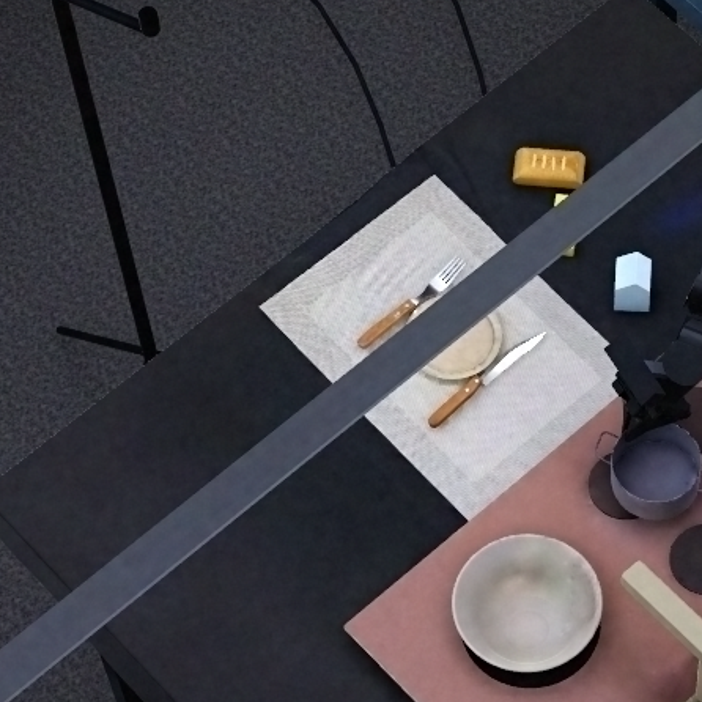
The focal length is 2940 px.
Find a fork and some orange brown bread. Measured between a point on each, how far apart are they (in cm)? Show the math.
Fork: at (365, 340), depth ≈ 391.9 cm
Orange brown bread: at (565, 162), depth ≈ 403.3 cm
Difference in the image plane ≈ 36.2 cm
Depth difference = 403.3 − 391.9 = 11.4 cm
Distance = √(difference in the image plane² + depth difference²) = √(36.2² + 11.4²) = 38.0 cm
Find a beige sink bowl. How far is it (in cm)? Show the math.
Location: (534, 622)
Edge pixels: (451, 602), (602, 602)
Apparent span = 602 − 451 = 151 px
Physical span ≈ 18.7 cm
Depth = focal length × physical span ÷ apparent span = 2940 × 18.7 ÷ 151 = 364.1 cm
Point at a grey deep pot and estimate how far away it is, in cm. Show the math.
Location: (660, 469)
Edge pixels: (615, 494), (689, 434)
Apparent span = √((689 − 615)² + (494 − 434)²) = 95 px
Physical span ≈ 12.1 cm
Depth = focal length × physical span ÷ apparent span = 2940 × 12.1 ÷ 95 = 374.5 cm
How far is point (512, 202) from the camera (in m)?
4.041
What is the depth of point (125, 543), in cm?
379.3
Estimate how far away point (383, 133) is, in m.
5.072
